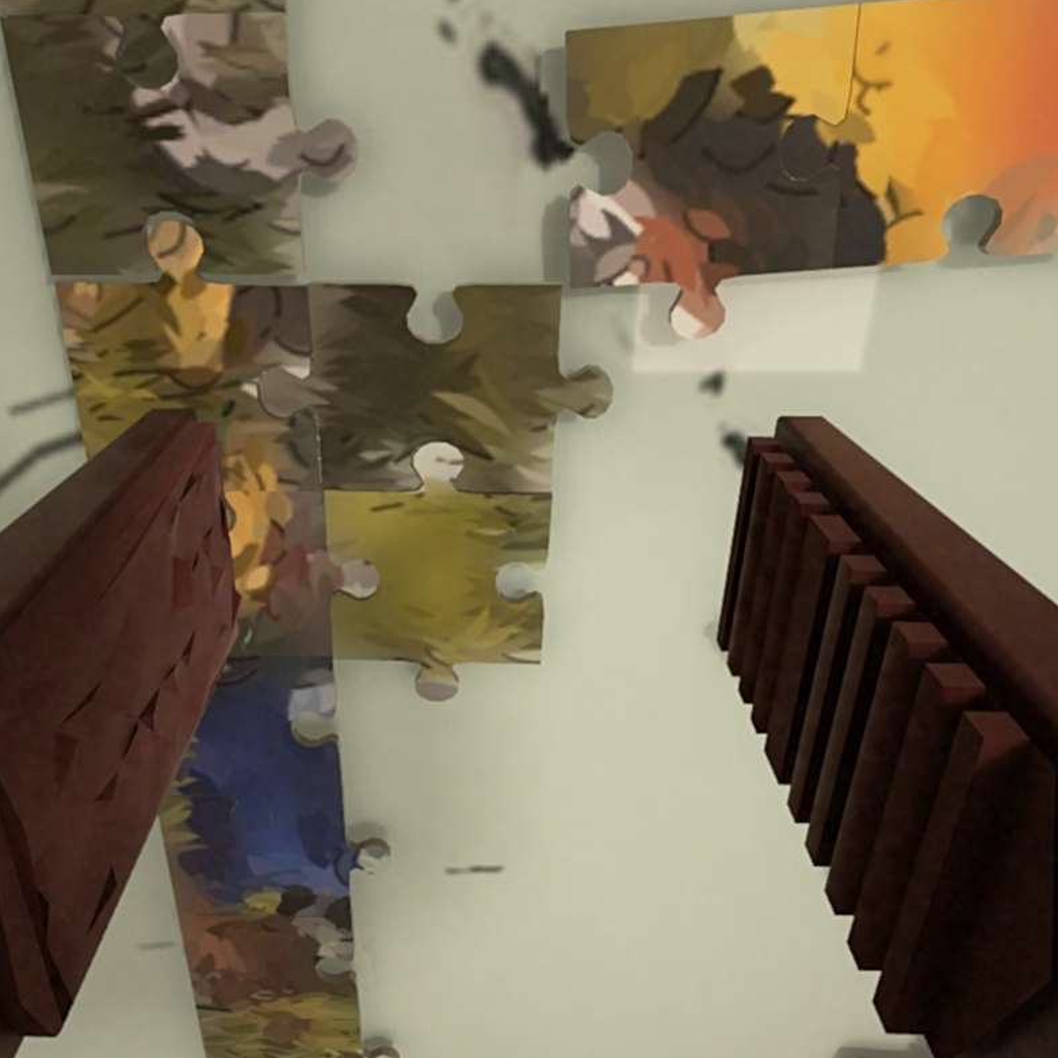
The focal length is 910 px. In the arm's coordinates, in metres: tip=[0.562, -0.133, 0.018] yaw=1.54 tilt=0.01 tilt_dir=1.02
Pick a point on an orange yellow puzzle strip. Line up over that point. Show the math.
Orange yellow puzzle strip: pixel (721, 141)
Where the gripper would land: (479, 397)
Gap right in the picture: about 0.027 m
Gap up in the picture: about 0.031 m
Picture right, in the arm's axes = (cos(yaw), sin(yaw)) = (cos(1.54), sin(1.54)) = (0.031, 1.000)
Picture up, in the arm's axes = (-sin(yaw), cos(yaw)) = (-1.000, 0.031)
Move = gap right * picture right + gap up * picture up = 0.027 * (0.031, 1.000) + 0.031 * (-1.000, 0.031) = (-0.030, 0.028) m
Goal = tip + move = (0.562, -0.133) + (-0.030, 0.028) = (0.532, -0.105) m
Distance to move = sqrt((-0.030)^2 + 0.028^2) = 0.041 m
Already lined up (within 0.02 m)? 0.041 >= 0.02, so no
